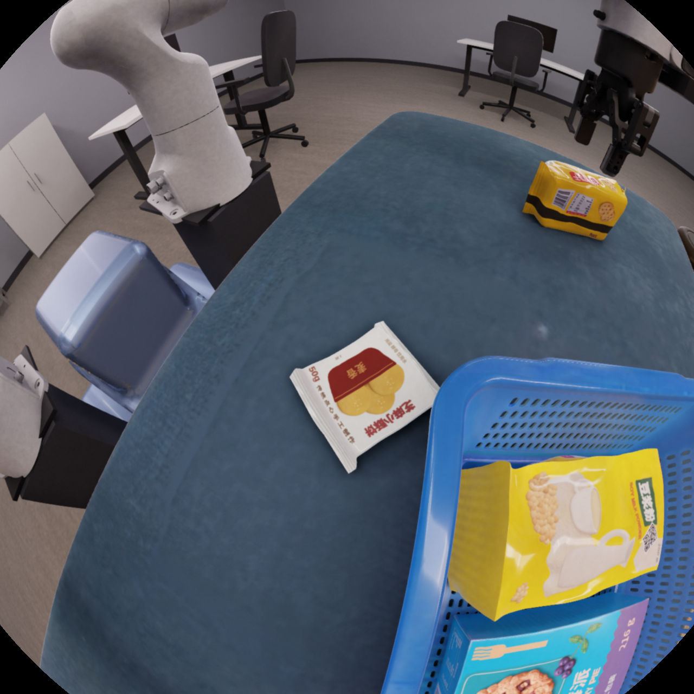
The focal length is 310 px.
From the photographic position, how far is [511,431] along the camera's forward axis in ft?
0.62

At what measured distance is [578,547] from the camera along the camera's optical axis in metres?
0.12

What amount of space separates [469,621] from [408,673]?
98 mm

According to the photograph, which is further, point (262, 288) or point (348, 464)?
point (262, 288)

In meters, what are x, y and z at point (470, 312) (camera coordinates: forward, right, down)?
(0.286, 0.122, -0.034)

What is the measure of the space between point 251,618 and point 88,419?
412 mm

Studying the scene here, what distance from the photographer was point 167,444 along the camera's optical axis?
24.5 cm

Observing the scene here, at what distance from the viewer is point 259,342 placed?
0.29 metres

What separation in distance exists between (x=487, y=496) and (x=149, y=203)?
24.87 inches

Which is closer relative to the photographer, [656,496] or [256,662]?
[656,496]

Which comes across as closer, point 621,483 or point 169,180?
point 621,483

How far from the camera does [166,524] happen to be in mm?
209

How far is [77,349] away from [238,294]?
0.25m

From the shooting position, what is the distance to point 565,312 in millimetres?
278

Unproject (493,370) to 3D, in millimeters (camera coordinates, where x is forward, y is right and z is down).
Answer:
(147, 76, 12)

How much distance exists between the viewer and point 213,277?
0.58m

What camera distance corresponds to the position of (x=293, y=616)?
172 millimetres

